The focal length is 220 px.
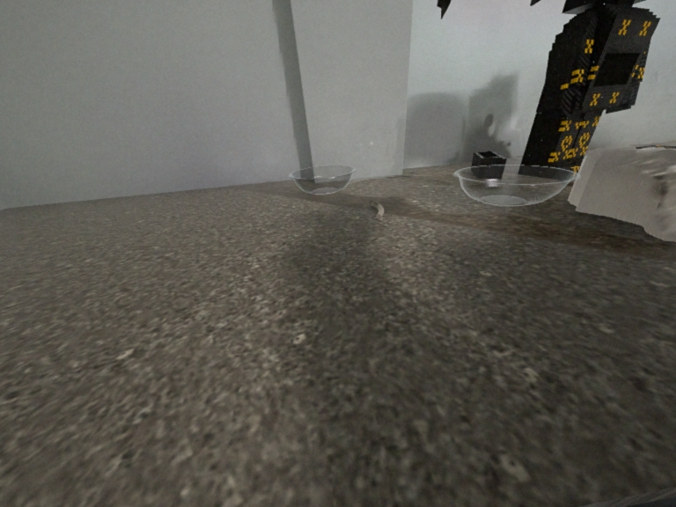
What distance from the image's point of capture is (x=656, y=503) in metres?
0.398

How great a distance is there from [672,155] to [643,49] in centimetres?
35.9

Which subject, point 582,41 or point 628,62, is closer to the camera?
point 582,41

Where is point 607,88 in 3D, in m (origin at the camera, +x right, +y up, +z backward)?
(0.539, 0.329, -0.438)

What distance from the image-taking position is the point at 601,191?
0.320m

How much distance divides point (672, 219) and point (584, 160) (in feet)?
0.472

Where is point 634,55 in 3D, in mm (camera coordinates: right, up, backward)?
(589, 394, -436)

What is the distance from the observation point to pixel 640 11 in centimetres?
40.1

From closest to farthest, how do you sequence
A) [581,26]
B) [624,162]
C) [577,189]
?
[624,162], [577,189], [581,26]

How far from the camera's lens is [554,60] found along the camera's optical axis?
411mm

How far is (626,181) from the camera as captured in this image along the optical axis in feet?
0.979

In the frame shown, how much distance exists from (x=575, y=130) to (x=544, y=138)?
0.187 feet

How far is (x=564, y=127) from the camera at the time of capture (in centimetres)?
46.9

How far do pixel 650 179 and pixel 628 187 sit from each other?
20 mm

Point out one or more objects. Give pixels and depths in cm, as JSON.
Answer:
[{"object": "empty clear bowl", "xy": [331, 181], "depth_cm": 50.7}]

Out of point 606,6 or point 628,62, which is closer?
point 606,6

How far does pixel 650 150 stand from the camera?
295mm

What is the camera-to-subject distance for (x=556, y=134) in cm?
48.1
